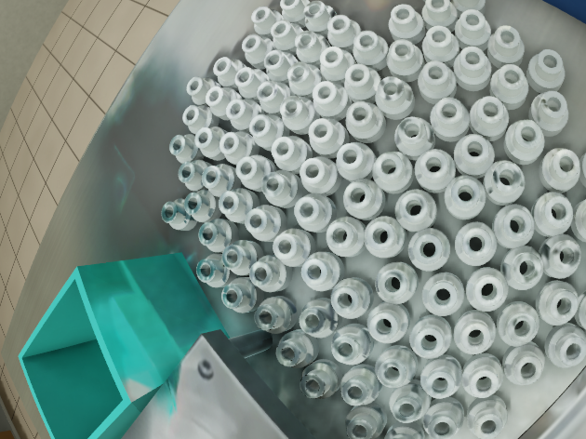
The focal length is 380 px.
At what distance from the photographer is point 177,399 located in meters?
0.233

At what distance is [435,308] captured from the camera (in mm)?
224

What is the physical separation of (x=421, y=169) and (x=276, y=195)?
10.8 cm

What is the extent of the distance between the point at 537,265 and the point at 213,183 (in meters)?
0.250

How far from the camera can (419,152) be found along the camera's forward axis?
251 millimetres

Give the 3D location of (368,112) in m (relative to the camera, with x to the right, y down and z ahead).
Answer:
(0.055, -0.076, 0.256)

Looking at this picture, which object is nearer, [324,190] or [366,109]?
[366,109]

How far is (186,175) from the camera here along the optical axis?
0.329 meters

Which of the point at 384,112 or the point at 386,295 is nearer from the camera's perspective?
the point at 386,295

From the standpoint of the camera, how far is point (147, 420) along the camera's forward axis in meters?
0.243

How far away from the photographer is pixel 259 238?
29.8 cm

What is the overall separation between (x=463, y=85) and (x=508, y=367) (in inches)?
7.93

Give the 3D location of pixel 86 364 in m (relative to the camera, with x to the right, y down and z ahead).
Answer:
(-0.211, 0.155, 0.332)

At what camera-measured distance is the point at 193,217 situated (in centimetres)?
32.8

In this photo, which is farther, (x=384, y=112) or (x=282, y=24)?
(x=282, y=24)

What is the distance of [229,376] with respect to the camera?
0.218 metres

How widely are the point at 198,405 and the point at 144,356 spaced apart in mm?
54
